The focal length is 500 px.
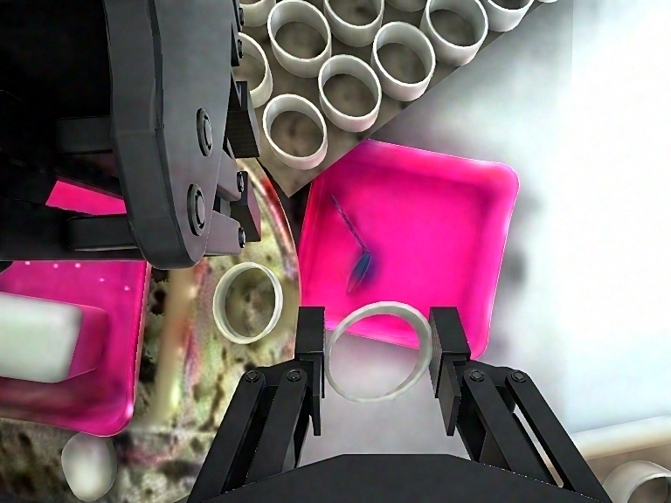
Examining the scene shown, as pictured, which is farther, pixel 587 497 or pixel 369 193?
pixel 369 193

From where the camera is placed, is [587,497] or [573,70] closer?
[587,497]

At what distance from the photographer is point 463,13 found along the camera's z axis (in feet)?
0.846

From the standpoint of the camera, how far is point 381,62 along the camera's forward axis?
259 millimetres

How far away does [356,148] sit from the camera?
0.882 feet

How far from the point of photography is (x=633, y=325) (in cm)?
28.0

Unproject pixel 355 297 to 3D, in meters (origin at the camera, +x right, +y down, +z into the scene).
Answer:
(0.011, 0.025, 0.278)

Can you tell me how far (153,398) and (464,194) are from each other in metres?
0.192

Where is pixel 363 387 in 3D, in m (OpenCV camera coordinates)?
(0.016, 0.074, 0.275)

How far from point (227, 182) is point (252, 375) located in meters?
0.062

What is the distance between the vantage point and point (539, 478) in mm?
103

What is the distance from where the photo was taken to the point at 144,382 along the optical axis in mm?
226

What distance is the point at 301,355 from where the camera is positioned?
0.442 ft

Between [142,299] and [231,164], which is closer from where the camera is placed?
[231,164]

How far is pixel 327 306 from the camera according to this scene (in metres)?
0.277

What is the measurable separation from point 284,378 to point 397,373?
0.527 feet

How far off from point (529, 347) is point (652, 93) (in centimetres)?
16.5
